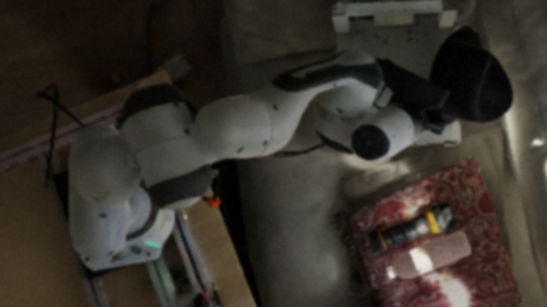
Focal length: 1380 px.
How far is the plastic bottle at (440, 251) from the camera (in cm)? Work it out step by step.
True span: about 18.5 cm
Opposite edges: (393, 271), (468, 241)
Apparent span = sqrt((468 - 393)^2 + (271 - 241)^2) = 81 px
Distance from the camera = focal length * true span / apparent span = 1380 * 18.5 / 81 = 315.2 cm
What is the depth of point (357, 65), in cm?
253.3
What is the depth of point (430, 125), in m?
2.740
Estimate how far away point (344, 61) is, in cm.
253.6
